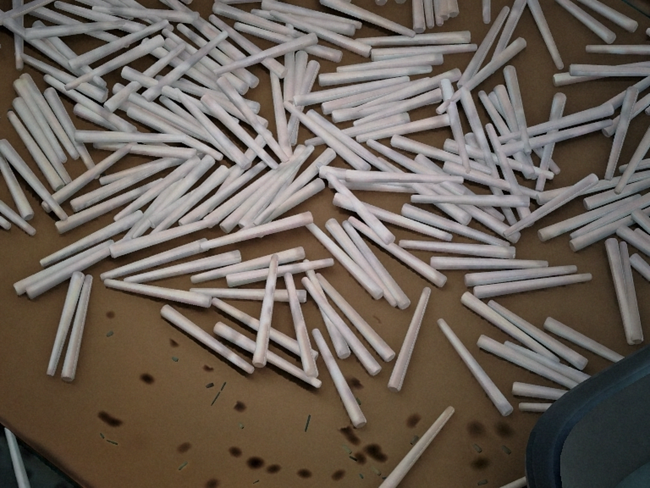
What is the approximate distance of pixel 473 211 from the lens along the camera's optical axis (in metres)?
0.972

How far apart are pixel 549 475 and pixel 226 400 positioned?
157 mm

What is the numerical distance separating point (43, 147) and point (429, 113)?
0.585 ft

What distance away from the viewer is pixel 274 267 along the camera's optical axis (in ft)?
3.126

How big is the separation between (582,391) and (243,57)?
0.821 ft

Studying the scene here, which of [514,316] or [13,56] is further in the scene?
[13,56]

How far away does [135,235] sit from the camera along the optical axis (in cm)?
96.6

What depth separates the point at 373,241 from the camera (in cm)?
97.0

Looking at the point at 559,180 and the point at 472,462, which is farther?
the point at 559,180

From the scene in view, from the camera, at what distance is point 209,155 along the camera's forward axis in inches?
38.61

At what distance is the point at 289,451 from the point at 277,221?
0.355ft

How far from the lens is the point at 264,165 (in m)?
0.984

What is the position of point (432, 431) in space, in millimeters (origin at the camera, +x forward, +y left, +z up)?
(919, -45, -80)

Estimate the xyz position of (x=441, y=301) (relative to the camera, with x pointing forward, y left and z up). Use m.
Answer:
(0.955, -0.051, -0.025)

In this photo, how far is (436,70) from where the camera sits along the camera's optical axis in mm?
1016

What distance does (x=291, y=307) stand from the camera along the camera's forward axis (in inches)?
37.15
